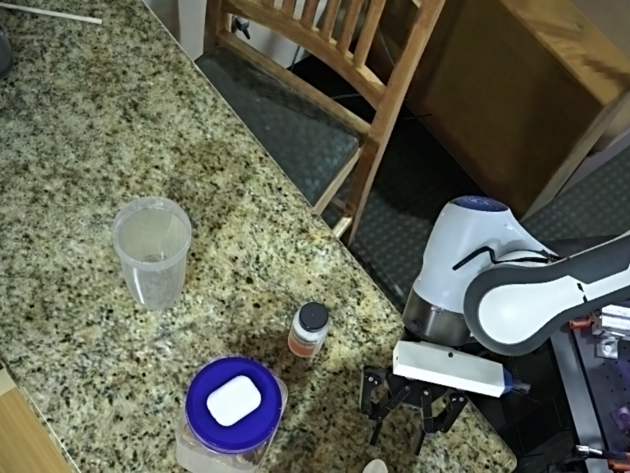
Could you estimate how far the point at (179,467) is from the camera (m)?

About 1.20 m.

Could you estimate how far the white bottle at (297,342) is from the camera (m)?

About 1.24 m.

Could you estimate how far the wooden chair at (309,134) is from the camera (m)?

About 1.85 m.

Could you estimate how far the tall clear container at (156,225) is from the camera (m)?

About 1.22 m.

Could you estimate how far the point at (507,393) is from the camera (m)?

About 2.34 m.

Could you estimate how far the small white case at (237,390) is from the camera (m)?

About 1.05 m.

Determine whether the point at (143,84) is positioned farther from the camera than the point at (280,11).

No.

